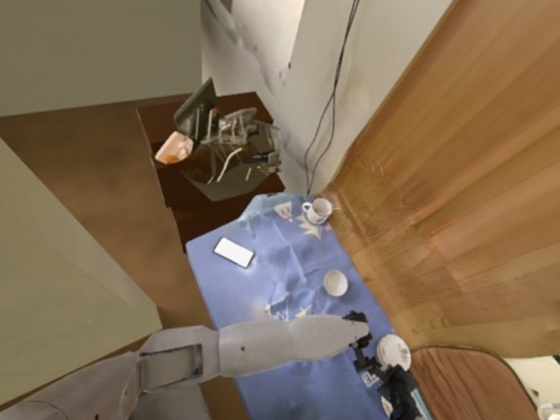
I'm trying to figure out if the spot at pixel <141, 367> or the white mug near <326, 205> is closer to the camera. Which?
The nearer one is the spot at pixel <141, 367>.
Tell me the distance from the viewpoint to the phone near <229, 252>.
Approximately 951 mm.
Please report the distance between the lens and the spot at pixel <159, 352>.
Its depth is about 544 mm.
